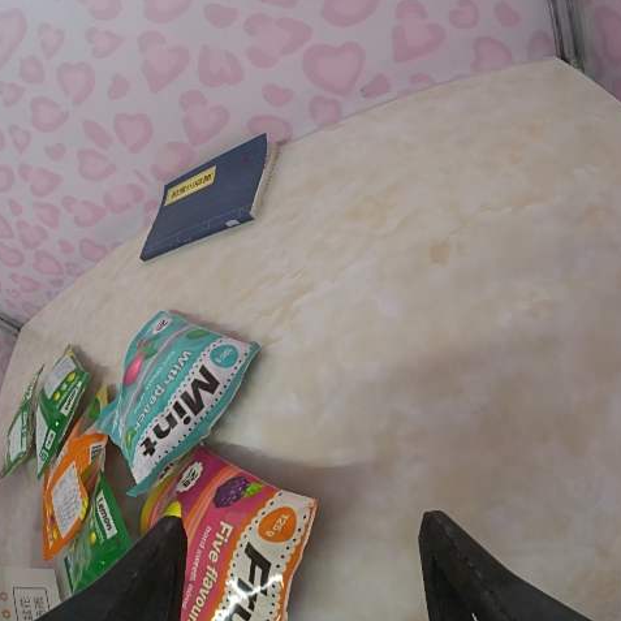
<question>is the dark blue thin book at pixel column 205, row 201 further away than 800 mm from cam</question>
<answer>No.</answer>
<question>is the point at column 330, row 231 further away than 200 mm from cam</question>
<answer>Yes.</answer>
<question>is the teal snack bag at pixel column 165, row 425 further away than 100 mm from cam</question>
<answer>Yes.</answer>
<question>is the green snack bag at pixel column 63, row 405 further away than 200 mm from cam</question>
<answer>Yes.</answer>
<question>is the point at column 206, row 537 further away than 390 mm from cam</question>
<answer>No.</answer>
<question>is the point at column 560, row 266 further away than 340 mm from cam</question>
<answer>No.</answer>
